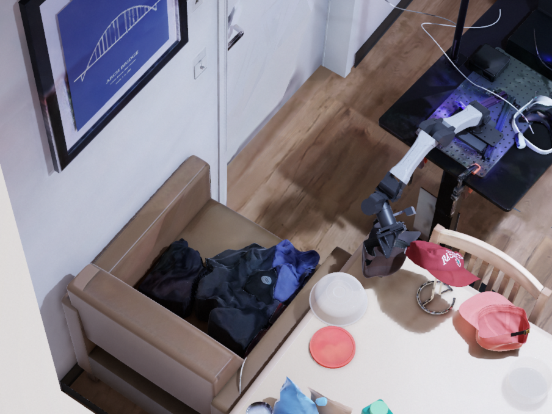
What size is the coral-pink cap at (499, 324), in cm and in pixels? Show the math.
Physical size ≈ 24.0 cm
Edges: (480, 293), (515, 349)
Apparent size = √((515 − 480)² + (349 − 293)²) = 66 px
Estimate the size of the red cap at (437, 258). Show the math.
Physical size ≈ 24.6 cm
Edges: (412, 241), (473, 282)
Apparent size = √((473 − 412)² + (282 − 241)²) = 73 px
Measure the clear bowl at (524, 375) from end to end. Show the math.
Physical size ≈ 16.1 cm
Edges: (518, 401), (539, 358)
Apparent size = √((539 − 518)² + (401 − 358)²) = 48 px
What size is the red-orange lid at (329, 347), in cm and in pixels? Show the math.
Physical size ≈ 15.7 cm
Edges: (309, 347), (355, 347)
Apparent size = 355 − 309 = 46 px
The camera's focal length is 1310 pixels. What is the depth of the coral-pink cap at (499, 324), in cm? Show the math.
Depth = focal length × physical size ÷ apparent size = 1310 × 24.0 ÷ 66 = 476.4 cm
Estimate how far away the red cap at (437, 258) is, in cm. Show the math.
Depth = focal length × physical size ÷ apparent size = 1310 × 24.6 ÷ 73 = 441.5 cm
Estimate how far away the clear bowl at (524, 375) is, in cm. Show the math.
Depth = focal length × physical size ÷ apparent size = 1310 × 16.1 ÷ 48 = 439.4 cm
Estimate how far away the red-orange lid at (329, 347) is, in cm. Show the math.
Depth = focal length × physical size ÷ apparent size = 1310 × 15.7 ÷ 46 = 447.1 cm
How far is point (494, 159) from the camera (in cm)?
474.4
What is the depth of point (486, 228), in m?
5.64
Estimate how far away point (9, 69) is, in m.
3.53
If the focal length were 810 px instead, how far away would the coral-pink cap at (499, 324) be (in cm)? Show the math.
Depth = focal length × physical size ÷ apparent size = 810 × 24.0 ÷ 66 = 294.5 cm
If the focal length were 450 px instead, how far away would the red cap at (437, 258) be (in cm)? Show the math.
Depth = focal length × physical size ÷ apparent size = 450 × 24.6 ÷ 73 = 151.6 cm
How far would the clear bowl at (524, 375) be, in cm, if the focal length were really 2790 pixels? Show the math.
Depth = focal length × physical size ÷ apparent size = 2790 × 16.1 ÷ 48 = 935.8 cm
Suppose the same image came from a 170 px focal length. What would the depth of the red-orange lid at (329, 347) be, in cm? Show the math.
Depth = focal length × physical size ÷ apparent size = 170 × 15.7 ÷ 46 = 58.0 cm
